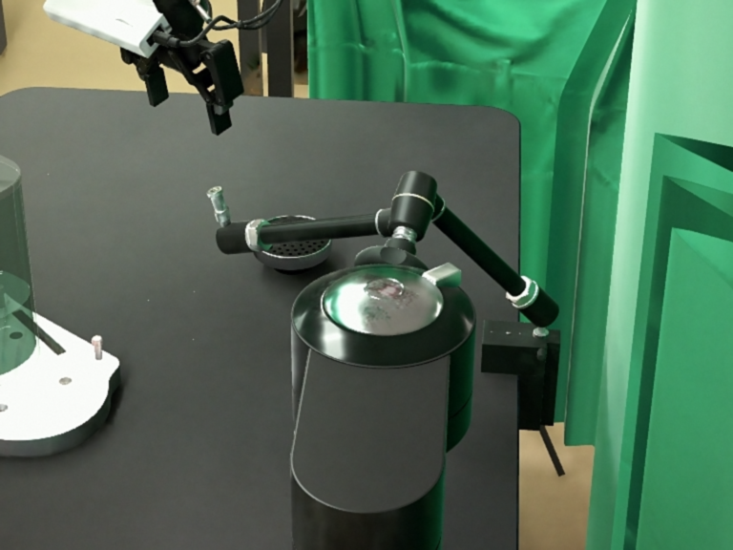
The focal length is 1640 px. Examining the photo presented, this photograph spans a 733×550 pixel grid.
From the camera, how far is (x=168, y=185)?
1.98 m

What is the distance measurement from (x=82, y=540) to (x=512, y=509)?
1.265 ft

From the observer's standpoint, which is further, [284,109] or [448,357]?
[284,109]

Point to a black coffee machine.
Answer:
(354, 429)

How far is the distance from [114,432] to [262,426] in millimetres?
143

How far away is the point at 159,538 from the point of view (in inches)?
57.20

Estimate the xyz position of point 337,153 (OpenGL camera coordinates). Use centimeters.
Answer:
(-3.6, 15.2, -205.0)

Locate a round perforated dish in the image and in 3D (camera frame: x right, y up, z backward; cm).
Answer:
(298, 265), at (-7.4, 1.0, -178.2)

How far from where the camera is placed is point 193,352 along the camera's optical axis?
5.543 ft

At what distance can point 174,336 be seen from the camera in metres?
1.71

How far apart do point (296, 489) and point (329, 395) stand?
0.09m

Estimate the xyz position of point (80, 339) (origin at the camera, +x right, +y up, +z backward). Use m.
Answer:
(-0.291, -0.066, -1.669)

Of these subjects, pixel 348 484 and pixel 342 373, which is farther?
pixel 342 373

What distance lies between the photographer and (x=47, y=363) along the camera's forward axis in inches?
64.34

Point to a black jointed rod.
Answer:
(413, 200)

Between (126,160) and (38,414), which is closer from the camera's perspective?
(38,414)

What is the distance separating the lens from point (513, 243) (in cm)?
187.2

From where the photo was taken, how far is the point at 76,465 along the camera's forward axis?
5.040 feet

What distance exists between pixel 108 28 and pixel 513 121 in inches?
30.39

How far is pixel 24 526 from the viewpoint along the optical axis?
146.4 centimetres
